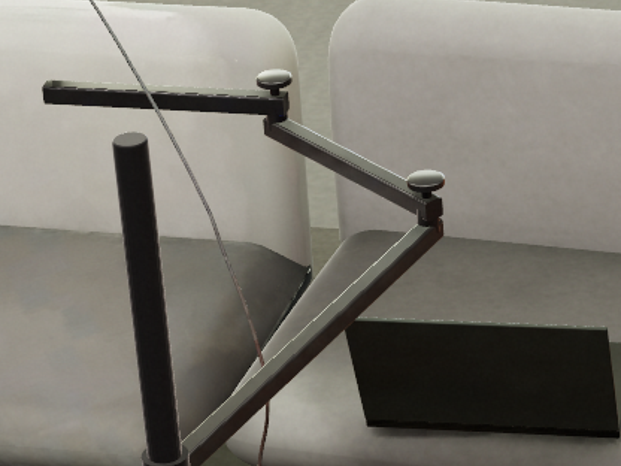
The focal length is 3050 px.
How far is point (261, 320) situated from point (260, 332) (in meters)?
0.02

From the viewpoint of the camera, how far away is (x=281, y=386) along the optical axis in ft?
9.07

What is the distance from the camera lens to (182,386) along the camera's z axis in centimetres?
421.5

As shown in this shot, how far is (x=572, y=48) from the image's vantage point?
171.50 inches

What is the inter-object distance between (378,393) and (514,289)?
44.5 cm

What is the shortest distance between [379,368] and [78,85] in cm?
88.6

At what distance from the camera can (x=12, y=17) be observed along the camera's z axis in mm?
4570

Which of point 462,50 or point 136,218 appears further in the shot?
point 462,50

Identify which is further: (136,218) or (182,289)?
(182,289)

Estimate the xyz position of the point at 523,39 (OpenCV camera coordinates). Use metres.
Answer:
(0.305, -0.277, 4.382)

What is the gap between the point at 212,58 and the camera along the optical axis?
4.47 metres

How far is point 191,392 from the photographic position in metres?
4.22

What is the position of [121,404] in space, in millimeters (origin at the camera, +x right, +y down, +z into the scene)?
(-259, 234, 4174)

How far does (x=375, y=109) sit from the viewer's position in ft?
14.74

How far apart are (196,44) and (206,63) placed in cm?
3.2

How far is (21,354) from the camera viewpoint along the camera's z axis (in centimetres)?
431.8

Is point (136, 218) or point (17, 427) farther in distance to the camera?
point (17, 427)
